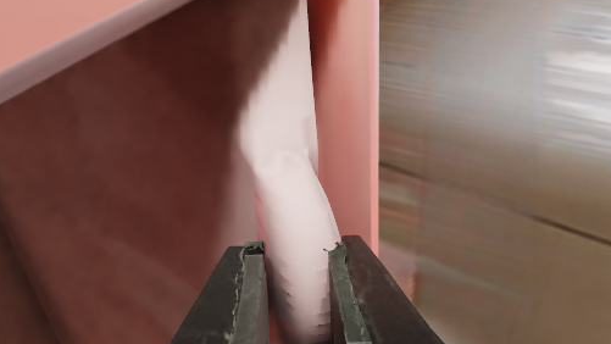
What's farther from the viewpoint: the surface at <414, 128> or the surface at <329, 225>? -> The surface at <414, 128>
How far into the scene is the surface at <609, 303>, counting from the camera? -> 49.2 cm
Can you tell how far the surface at <475, 308> is from the camera? -> 50.1 cm
What's the distance from my viewpoint to the surface at <416, 248>? -> 55.1 cm
Determine whether the surface at <590, 59> is located at a distance greater than 110 cm from the camera. Return a boolean. -> False
The surface at <548, 337> is how far from the camera? -> 47.6 cm
Tell me the distance between the surface at <416, 248> and the surface at <414, 128>. -> 15.5 cm
Distance from the surface at <329, 225> to the surface at <609, 303>? -> 45.7 cm
